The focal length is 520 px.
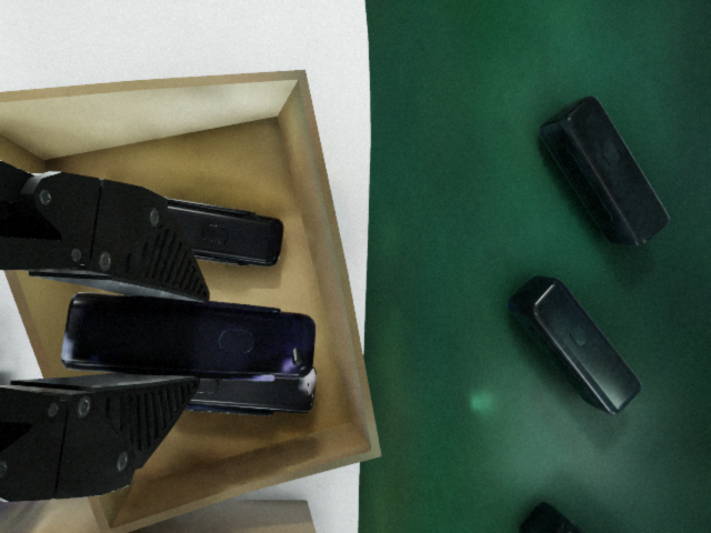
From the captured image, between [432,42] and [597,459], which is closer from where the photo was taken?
[432,42]

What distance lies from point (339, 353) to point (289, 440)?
61 millimetres

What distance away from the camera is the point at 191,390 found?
7.51 inches

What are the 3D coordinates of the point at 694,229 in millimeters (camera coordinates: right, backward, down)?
(242, -372, -26)

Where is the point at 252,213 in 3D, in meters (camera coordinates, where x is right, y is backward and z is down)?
(-0.054, -0.277, -0.028)

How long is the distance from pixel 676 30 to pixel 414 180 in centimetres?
21.4

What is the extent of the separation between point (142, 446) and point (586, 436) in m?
0.312

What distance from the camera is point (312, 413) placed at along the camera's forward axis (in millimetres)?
307

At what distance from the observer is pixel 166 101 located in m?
0.238

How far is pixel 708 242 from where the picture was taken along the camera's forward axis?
375 mm

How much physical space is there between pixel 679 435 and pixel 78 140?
43.5cm

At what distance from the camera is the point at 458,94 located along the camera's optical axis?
1.075 feet

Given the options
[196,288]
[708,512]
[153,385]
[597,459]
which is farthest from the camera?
[708,512]

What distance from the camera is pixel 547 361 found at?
354 millimetres

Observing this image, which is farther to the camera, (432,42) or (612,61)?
(612,61)

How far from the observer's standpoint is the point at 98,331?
182mm

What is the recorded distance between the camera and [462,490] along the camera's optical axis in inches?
13.66

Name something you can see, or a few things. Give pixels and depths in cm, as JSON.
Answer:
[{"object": "black rectangular block", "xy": [624, 185], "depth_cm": 31.9}]
